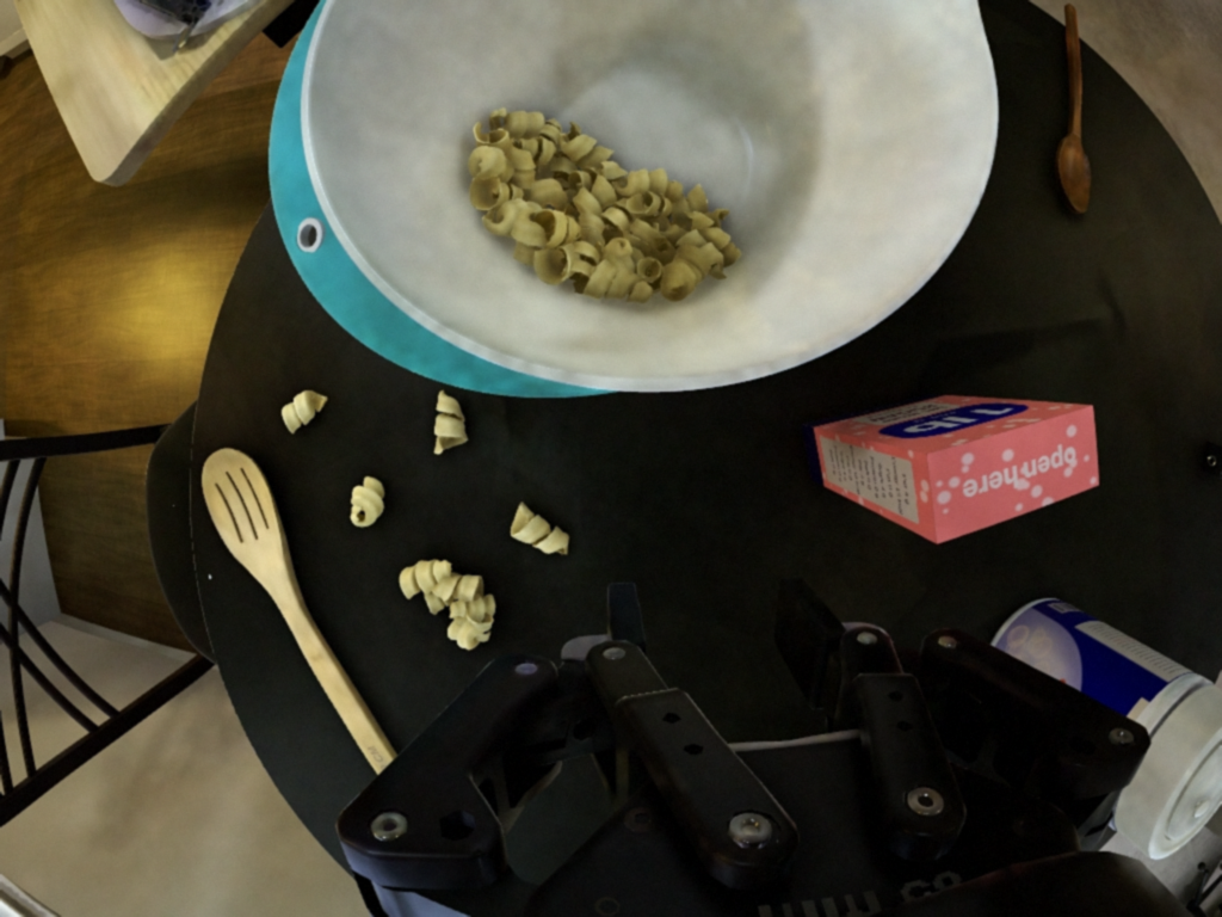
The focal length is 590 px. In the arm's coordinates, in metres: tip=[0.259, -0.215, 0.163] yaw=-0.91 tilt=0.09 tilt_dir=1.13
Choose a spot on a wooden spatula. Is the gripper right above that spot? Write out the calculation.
Wooden spatula: pixel (266, 547)
Spot straight below the gripper: (657, 489)
Gap right in the picture ≈ -0.271 m
Gap up in the picture ≈ -0.042 m
Picture right, in the arm's axes = (cos(yaw), sin(yaw)) = (cos(-0.91), sin(-0.91)) = (0.614, -0.790)
Picture up, in the arm's axes = (-sin(yaw), cos(yaw)) = (0.790, 0.614)
Move = gap right × picture right + gap up × picture up = -0.271 × (0.614, -0.790) + (-0.042) × (0.790, 0.614) = (-0.200, 0.188) m
New position = tip + move = (0.259, -0.215) + (-0.200, 0.188) = (0.059, -0.027) m
Distance to move = √((-0.200)² + 0.188²) = 0.274 m
Lined up (within 0.02 m)? 0.274 ≥ 0.02, so no
